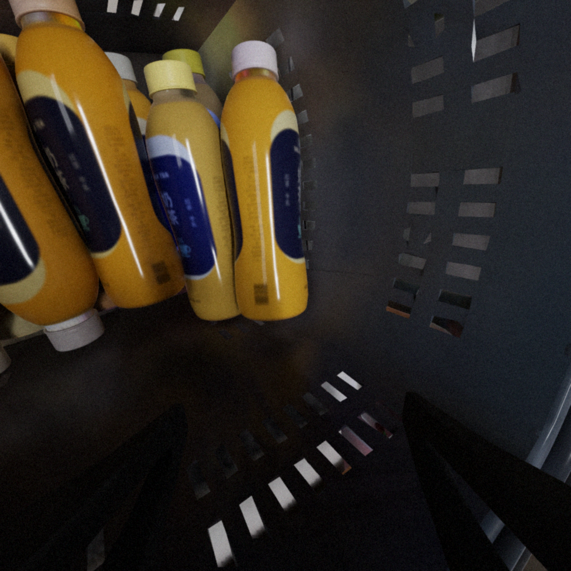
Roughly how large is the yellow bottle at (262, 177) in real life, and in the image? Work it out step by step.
Real span ≈ 22.0 cm
Edges: (251, 40), (275, 320)
Apparent span = √((275 - 251)² + (320 - 40)²) = 281 px
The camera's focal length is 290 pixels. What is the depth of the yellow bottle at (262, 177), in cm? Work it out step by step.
Distance from the camera = focal length × real span / apparent span = 290 × 22.0 / 281 = 22.7 cm
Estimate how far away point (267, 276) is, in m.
0.237
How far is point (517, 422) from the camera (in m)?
0.155
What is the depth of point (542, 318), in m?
0.154
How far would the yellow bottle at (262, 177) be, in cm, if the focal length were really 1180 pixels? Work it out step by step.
Distance from the camera = focal length × real span / apparent span = 1180 × 22.0 / 281 = 92.4 cm
